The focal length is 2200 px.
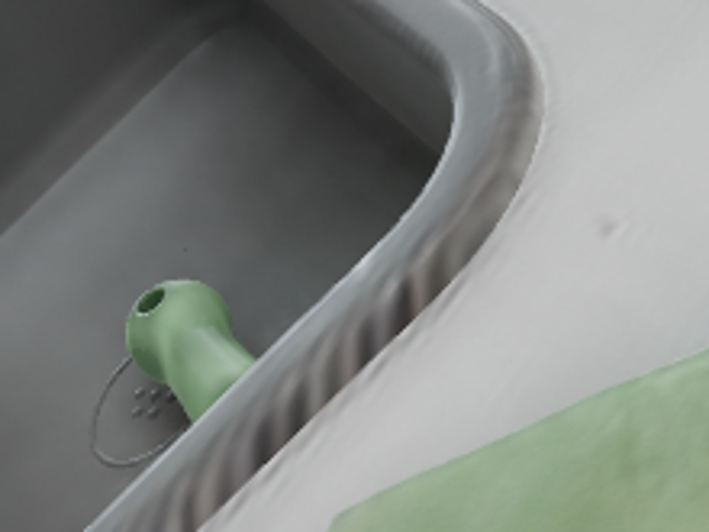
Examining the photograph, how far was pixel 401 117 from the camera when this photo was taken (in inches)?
16.64

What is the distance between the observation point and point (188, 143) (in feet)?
1.60

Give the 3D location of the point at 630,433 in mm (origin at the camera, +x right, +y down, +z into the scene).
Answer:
(32, 19, 252)

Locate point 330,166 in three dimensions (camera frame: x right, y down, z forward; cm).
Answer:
(-0.5, -2.0, 44.9)

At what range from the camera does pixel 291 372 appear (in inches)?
11.92

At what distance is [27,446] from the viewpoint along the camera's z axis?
1.487 feet

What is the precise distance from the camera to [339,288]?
308mm

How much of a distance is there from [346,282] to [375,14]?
5.9cm

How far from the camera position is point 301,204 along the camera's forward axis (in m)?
0.45

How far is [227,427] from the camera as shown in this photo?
30.4 centimetres

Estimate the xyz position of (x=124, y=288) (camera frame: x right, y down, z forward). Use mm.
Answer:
(-49, 5, 468)

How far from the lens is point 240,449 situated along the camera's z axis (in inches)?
11.90

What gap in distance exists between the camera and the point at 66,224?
500 millimetres
